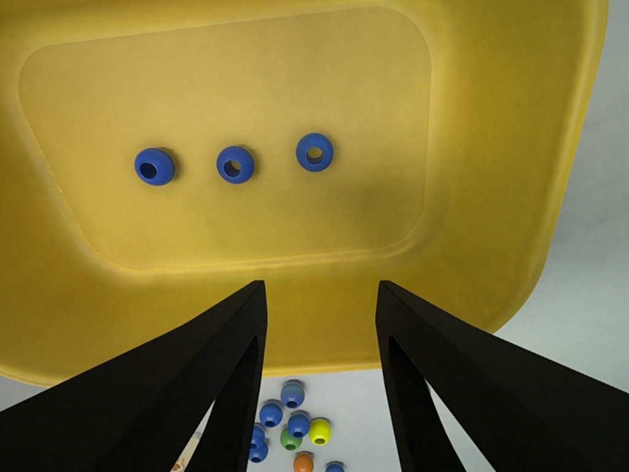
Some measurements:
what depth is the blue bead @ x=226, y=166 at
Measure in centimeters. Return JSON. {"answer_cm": 15.1}
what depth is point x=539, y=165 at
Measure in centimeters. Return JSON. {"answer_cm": 9.9}
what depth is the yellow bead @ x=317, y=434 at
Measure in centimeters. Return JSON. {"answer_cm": 24.5}
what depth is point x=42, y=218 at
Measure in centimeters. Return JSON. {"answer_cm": 16.5}
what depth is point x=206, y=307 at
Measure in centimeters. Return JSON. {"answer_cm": 16.8}
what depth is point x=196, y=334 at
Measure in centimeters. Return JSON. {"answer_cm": 4.4}
